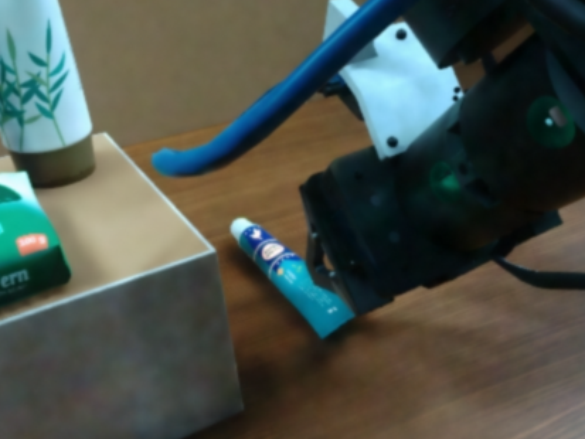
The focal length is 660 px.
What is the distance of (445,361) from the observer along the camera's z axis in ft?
1.224

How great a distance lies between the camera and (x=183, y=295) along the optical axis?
0.979ft

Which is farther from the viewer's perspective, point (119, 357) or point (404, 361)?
point (404, 361)

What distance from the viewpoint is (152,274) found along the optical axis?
28.6 centimetres

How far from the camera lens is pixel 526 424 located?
329 mm

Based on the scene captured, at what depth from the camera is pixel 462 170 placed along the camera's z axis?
0.795 ft

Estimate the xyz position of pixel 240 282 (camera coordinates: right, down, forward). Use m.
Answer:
(-0.037, 0.044, 0.458)

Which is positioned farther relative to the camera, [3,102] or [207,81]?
[207,81]

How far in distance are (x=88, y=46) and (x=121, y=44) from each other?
0.031 m

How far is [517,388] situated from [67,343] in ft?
0.765

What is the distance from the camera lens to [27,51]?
328 mm

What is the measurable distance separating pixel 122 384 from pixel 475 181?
7.15 inches

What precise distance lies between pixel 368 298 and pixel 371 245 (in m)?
0.035

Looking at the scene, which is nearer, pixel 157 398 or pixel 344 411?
pixel 157 398

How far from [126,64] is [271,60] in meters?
0.160

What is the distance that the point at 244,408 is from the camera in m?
0.351

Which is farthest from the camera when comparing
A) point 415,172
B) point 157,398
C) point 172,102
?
point 172,102

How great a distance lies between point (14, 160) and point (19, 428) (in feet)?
0.499

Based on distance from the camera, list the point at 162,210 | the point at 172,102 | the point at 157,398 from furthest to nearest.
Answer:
the point at 172,102 → the point at 162,210 → the point at 157,398

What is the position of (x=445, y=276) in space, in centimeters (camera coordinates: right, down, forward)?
(6.9, 2.6, 29.6)

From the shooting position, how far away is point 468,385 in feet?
1.165

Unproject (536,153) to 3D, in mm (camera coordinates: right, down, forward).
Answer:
(78, -21, 210)

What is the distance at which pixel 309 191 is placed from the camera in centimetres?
30.2
